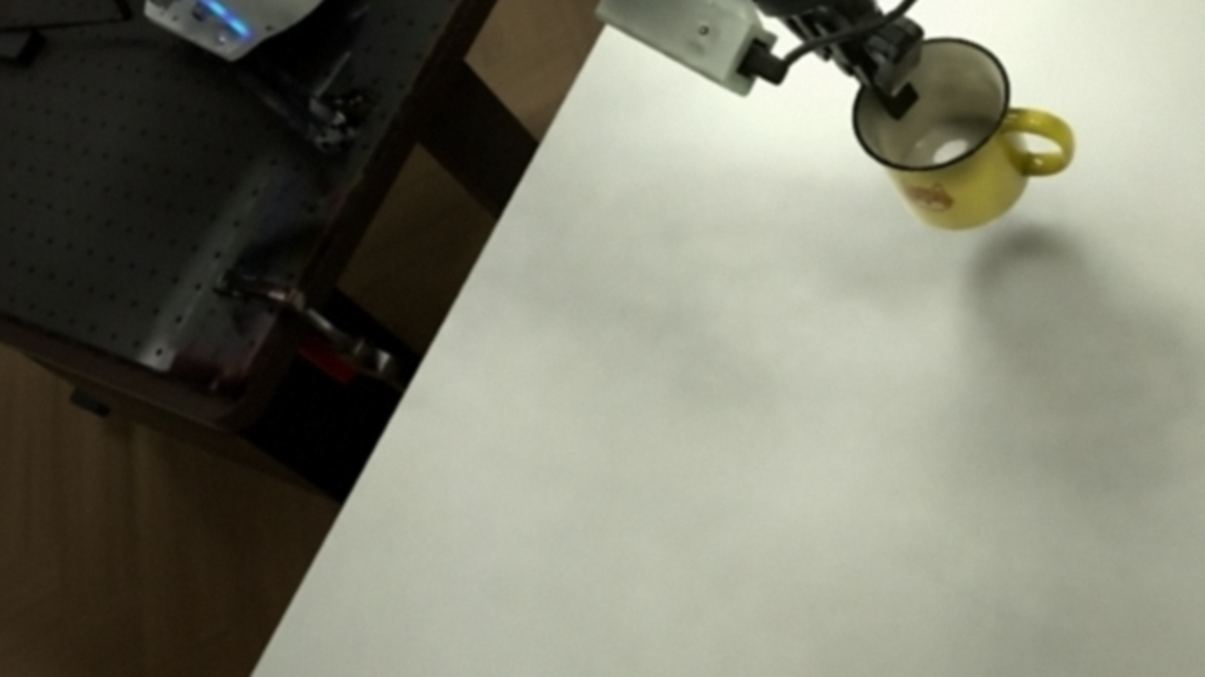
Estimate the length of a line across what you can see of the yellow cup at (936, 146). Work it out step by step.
True span ≈ 9.1 cm
Opposite edges: (889, 181), (1009, 92)
Apparent span = sqrt((1009 - 889)^2 + (181 - 92)^2) = 149 px
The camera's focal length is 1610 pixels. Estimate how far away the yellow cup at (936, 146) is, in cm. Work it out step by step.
Depth = focal length * true span / apparent span = 1610 * 9.1 / 149 = 98.3 cm
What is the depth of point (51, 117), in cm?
153.0
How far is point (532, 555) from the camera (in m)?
1.089
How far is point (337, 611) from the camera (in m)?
1.140
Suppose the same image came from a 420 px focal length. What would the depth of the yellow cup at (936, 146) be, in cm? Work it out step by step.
Depth = focal length * true span / apparent span = 420 * 9.1 / 149 = 25.7 cm
